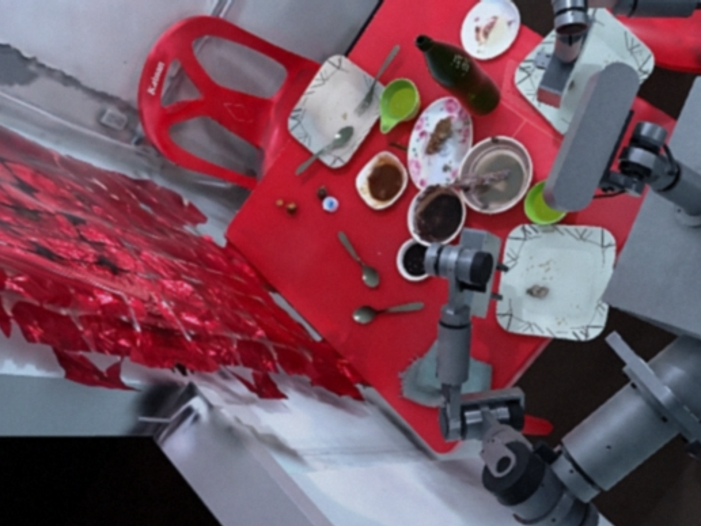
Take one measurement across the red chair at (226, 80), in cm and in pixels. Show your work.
True span: about 39.4 cm
Edges: (186, 168), (249, 32)
Apparent span = sqrt((249 - 186)^2 + (168 - 32)^2) = 150 px
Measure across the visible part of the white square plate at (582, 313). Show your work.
True span: about 20.9 cm
Edges: (549, 337), (562, 225)
Apparent span = sqrt((562 - 549)^2 + (337 - 225)^2) = 113 px
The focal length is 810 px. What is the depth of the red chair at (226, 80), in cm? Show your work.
Depth = focal length * true span / apparent span = 810 * 39.4 / 150 = 212.8 cm
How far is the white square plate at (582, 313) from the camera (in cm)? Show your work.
Depth = focal length * true span / apparent span = 810 * 20.9 / 113 = 149.8 cm
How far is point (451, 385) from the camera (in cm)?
127.3
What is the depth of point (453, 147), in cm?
165.7
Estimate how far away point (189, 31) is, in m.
2.039
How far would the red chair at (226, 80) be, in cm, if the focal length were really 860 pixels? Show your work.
Depth = focal length * true span / apparent span = 860 * 39.4 / 150 = 225.9 cm
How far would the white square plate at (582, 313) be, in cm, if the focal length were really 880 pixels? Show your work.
Depth = focal length * true span / apparent span = 880 * 20.9 / 113 = 162.8 cm
